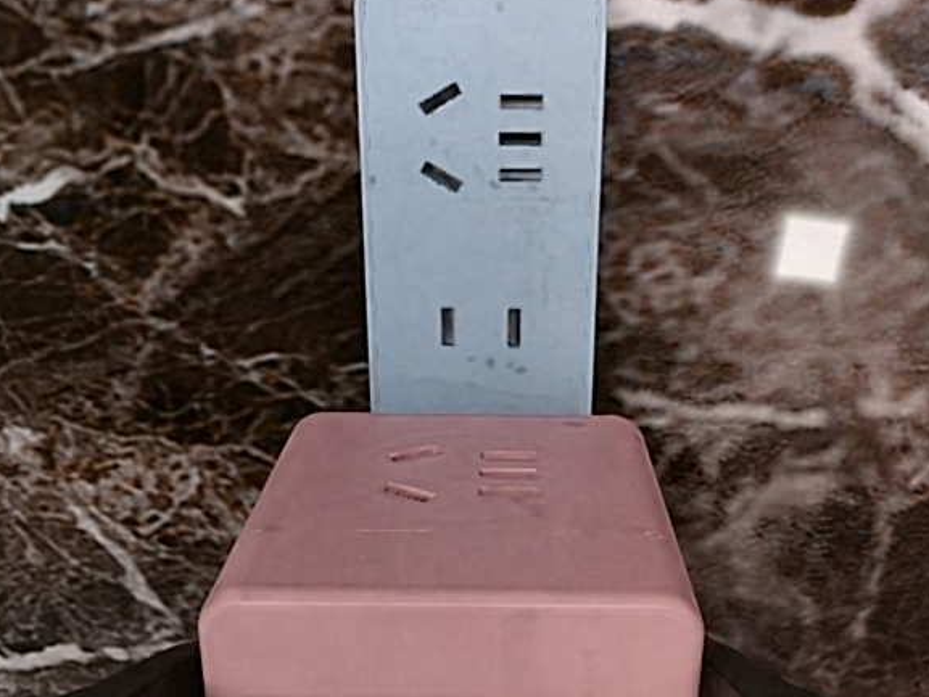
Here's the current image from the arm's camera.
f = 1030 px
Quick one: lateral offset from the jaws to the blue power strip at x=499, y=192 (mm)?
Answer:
6 to the right
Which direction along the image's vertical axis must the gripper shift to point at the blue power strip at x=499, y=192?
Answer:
up
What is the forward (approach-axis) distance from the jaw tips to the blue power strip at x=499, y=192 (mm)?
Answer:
59
